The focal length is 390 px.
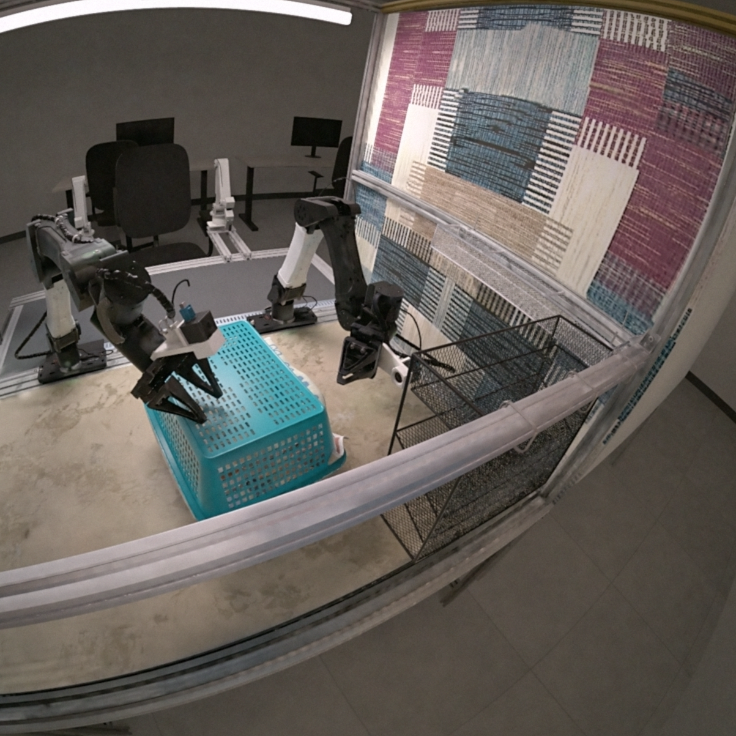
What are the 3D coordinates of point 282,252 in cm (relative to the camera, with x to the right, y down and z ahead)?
(-35.0, -47.5, 152.2)

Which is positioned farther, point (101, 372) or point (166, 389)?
point (101, 372)

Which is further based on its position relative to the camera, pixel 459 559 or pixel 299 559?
pixel 459 559

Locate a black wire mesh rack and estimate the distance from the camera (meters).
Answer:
(478, 511), 0.519 meters

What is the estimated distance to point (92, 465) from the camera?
1.988 feet

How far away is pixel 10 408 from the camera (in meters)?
0.644

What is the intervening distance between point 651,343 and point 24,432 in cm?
124.1

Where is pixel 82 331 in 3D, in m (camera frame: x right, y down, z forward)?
(-0.832, -0.109, 0.910)

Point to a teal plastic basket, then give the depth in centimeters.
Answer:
[208,507], 47.3 centimeters

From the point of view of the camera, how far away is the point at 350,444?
781 millimetres

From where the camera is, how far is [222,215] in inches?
58.61

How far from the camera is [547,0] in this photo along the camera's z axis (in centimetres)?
45.5

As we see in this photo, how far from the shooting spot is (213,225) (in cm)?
150.7

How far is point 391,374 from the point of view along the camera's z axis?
0.694 metres

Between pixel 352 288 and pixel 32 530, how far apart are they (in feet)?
2.607

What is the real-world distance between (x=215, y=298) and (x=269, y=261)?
34.6 centimetres

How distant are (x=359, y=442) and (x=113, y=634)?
23.25 inches

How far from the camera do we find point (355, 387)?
922 millimetres

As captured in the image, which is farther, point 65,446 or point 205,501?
point 65,446
